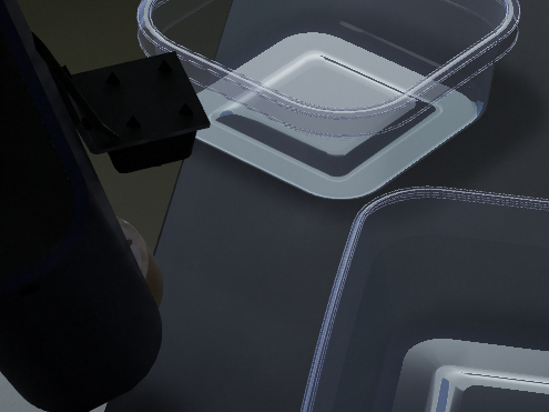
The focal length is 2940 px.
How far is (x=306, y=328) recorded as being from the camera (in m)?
1.020

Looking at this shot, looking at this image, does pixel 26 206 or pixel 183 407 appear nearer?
pixel 26 206

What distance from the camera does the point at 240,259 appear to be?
105.2 centimetres

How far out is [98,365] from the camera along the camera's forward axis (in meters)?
0.779

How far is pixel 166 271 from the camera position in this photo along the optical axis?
3.429 ft

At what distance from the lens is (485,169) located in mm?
1102

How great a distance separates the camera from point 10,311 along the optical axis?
736mm

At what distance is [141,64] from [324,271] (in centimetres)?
22.4

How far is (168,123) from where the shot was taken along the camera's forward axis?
82.9 cm

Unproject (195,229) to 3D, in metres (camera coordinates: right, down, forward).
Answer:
(-0.029, 0.008, 1.066)

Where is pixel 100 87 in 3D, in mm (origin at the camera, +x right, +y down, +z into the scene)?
(-49, -34, 833)

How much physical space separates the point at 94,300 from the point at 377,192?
0.347m

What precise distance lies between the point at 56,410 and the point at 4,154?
86mm

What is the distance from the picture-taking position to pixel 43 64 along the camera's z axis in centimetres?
82.9

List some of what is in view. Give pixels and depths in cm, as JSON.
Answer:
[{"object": "clear container", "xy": [321, 84], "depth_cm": 114.0}]

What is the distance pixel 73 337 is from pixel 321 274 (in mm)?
294

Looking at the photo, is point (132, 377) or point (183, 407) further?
point (183, 407)
